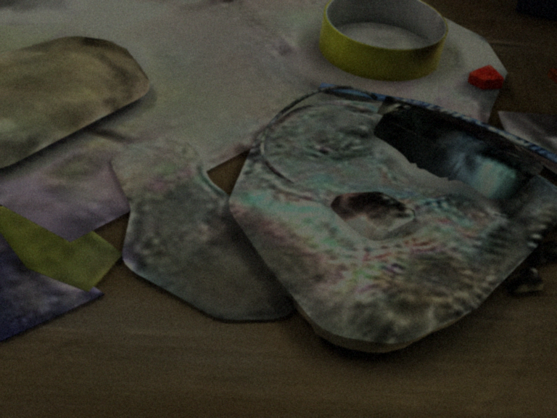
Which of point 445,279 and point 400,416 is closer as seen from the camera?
point 400,416

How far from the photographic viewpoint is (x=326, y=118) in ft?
2.170

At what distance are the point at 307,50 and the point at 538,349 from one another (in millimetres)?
290

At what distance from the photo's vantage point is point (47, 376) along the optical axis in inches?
19.27

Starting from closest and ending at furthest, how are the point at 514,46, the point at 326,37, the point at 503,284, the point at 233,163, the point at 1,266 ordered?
1. the point at 1,266
2. the point at 503,284
3. the point at 233,163
4. the point at 326,37
5. the point at 514,46

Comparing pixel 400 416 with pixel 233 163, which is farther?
pixel 233 163

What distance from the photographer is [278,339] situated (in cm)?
52.4

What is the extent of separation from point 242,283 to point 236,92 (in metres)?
0.180

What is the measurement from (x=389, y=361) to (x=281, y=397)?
0.060 metres

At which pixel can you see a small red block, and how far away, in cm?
[487, 73], 72.8 cm

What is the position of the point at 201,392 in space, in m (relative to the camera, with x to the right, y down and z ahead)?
(-0.035, 0.083, 0.493)

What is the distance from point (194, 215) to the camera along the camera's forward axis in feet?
1.912

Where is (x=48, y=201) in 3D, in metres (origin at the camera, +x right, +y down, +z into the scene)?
(-0.123, -0.004, 0.582)

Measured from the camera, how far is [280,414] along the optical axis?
48.8cm

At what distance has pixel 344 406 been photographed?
19.52 inches

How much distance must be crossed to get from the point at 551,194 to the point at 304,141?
0.146 meters

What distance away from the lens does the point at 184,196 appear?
23.38 inches

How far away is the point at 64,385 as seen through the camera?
0.486 metres
